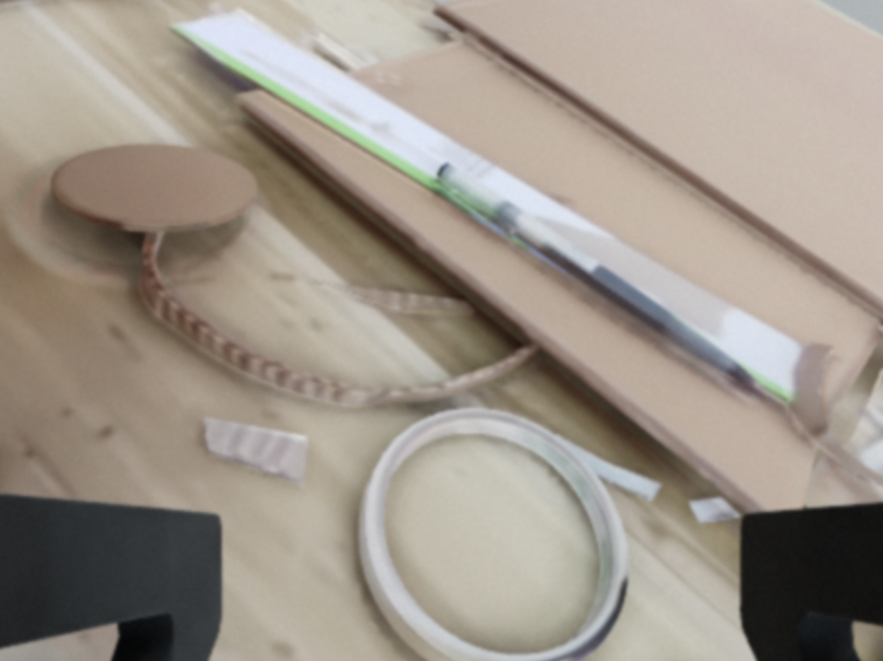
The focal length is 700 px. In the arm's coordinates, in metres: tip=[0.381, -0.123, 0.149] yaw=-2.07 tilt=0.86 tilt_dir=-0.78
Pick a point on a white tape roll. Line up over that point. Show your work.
White tape roll: pixel (375, 558)
Where the gripper would land: below the image
Gap right in the image ≈ 0.009 m
Gap up in the image ≈ 0.052 m
Image right, in the arm's axes = (cos(yaw), sin(yaw)) = (cos(-2.07), sin(-2.07)) = (-0.479, -0.878)
Image up, in the arm's axes = (-sin(yaw), cos(yaw)) = (0.878, -0.479)
Move = gap right × image right + gap up × image up = 0.009 × (-0.479, -0.878) + 0.052 × (0.878, -0.479) = (0.041, -0.033) m
New position = tip + move = (0.381, -0.123) + (0.041, -0.033) = (0.422, -0.156) m
Distance to move = √(0.041² + (-0.033)²) = 0.053 m
Lined up before moving (within 0.02 m)? 0.053 ≥ 0.02, so no
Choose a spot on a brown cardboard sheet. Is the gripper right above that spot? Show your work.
Brown cardboard sheet: pixel (742, 269)
Where the gripper would land: below the image
Gap right in the image ≈ 0.176 m
Gap up in the image ≈ 0.212 m
Image right, in the arm's axes = (cos(yaw), sin(yaw)) = (cos(-2.07), sin(-2.07)) = (-0.479, -0.878)
Image up, in the arm's axes = (-sin(yaw), cos(yaw)) = (0.878, -0.479)
Move = gap right × image right + gap up × image up = 0.176 × (-0.479, -0.878) + 0.212 × (0.878, -0.479) = (0.102, -0.256) m
New position = tip + move = (0.381, -0.123) + (0.102, -0.256) = (0.483, -0.379) m
Distance to move = √(0.102² + (-0.256)²) = 0.276 m
Lined up (within 0.02 m)? 0.276 ≥ 0.02, so no
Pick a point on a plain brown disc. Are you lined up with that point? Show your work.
Plain brown disc: pixel (207, 181)
Where the gripper would land: below the image
Gap right in the image ≈ -0.075 m
Gap up in the image ≈ 0.197 m
Image right, in the arm's axes = (cos(yaw), sin(yaw)) = (cos(-2.07), sin(-2.07)) = (-0.479, -0.878)
Image up, in the arm's axes = (-sin(yaw), cos(yaw)) = (0.878, -0.479)
Move = gap right × image right + gap up × image up = -0.075 × (-0.479, -0.878) + 0.197 × (0.878, -0.479) = (0.209, -0.029) m
New position = tip + move = (0.381, -0.123) + (0.209, -0.029) = (0.590, -0.152) m
Distance to move = √(0.209² + (-0.029)²) = 0.211 m
Lined up (within 0.02 m)? 0.211 ≥ 0.02, so no
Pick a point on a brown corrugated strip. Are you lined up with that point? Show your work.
Brown corrugated strip: pixel (254, 367)
Where the gripper would land: below the image
Gap right in the image ≈ -0.038 m
Gap up in the image ≈ 0.114 m
Image right, in the arm's axes = (cos(yaw), sin(yaw)) = (cos(-2.07), sin(-2.07)) = (-0.479, -0.878)
Image up, in the arm's axes = (-sin(yaw), cos(yaw)) = (0.878, -0.479)
Move = gap right × image right + gap up × image up = -0.038 × (-0.479, -0.878) + 0.114 × (0.878, -0.479) = (0.118, -0.021) m
New position = tip + move = (0.381, -0.123) + (0.118, -0.021) = (0.499, -0.144) m
Distance to move = √(0.118² + (-0.021)²) = 0.120 m
Lined up (within 0.02 m)? 0.120 ≥ 0.02, so no
